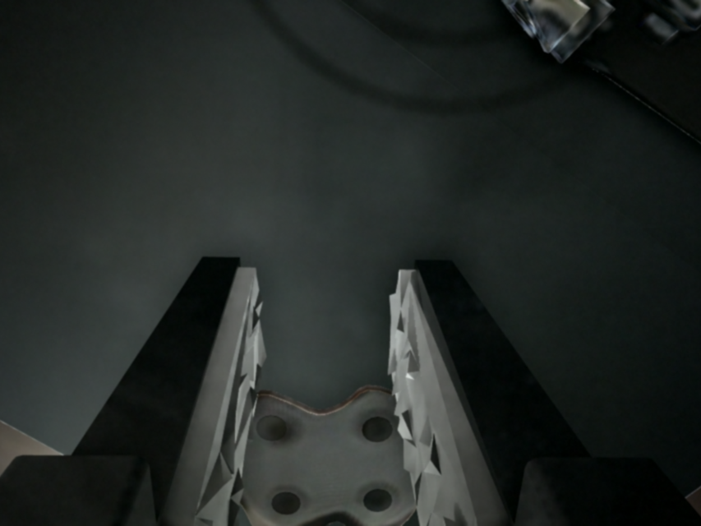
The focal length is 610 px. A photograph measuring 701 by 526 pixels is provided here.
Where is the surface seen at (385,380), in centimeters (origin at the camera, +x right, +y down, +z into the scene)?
(0.6, 2.1, 10.6)

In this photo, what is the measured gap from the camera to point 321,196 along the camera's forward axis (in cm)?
9.3

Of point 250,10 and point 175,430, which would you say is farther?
point 250,10

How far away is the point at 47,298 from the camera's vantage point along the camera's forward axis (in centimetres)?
10.3

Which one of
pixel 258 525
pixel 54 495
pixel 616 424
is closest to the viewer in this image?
pixel 54 495

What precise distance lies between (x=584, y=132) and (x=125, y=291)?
0.250 ft

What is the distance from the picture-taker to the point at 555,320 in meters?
0.10

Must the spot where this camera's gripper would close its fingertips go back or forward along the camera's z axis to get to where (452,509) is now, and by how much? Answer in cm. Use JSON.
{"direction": "back", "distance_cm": 3.2}

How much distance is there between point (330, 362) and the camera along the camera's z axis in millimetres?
105

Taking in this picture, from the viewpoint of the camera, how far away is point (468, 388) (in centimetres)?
4.8

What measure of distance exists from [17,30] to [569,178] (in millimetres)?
81

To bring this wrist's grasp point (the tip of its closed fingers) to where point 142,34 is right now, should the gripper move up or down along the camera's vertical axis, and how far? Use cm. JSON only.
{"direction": "up", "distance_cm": 3.9}

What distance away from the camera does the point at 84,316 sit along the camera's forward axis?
0.10 metres

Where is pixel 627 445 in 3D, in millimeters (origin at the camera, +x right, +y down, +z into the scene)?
(49, 32, 109)

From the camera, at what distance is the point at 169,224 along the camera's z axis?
0.10 metres

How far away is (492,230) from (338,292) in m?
0.03

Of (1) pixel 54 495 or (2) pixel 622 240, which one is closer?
(1) pixel 54 495

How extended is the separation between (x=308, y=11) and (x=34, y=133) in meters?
0.04

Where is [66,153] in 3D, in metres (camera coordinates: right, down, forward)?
(-0.043, -0.017, 0.092)

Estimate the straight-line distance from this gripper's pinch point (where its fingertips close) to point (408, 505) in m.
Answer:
0.03

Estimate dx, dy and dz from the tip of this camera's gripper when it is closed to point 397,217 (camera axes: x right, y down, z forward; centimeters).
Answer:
(1.0, -1.4, 2.0)

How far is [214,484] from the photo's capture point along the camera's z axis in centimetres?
4.0

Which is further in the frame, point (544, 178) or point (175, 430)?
point (544, 178)

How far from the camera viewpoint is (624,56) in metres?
0.08

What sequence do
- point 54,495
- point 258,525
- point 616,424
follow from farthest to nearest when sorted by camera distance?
point 616,424 > point 258,525 > point 54,495

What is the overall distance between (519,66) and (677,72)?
0.02 metres

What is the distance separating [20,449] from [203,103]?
5.17 inches
